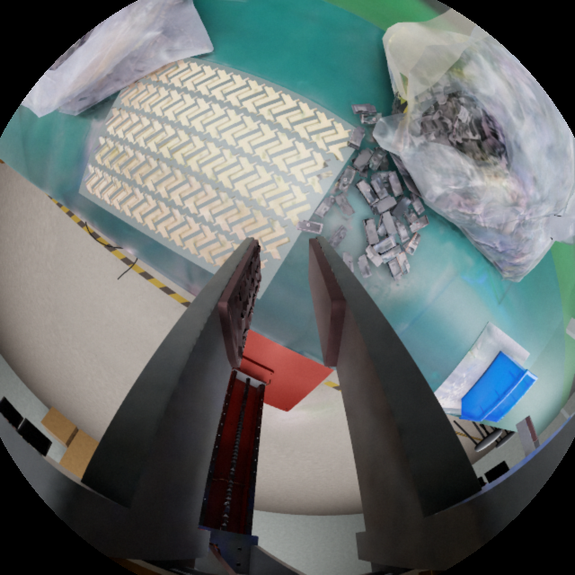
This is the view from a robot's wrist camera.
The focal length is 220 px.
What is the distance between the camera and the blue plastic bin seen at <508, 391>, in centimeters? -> 19.1
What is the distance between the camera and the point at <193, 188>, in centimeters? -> 16.8
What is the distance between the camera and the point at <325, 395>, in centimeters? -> 125.5
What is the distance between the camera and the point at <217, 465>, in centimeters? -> 45.0
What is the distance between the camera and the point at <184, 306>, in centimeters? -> 102.1
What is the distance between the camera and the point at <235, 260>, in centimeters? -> 6.7
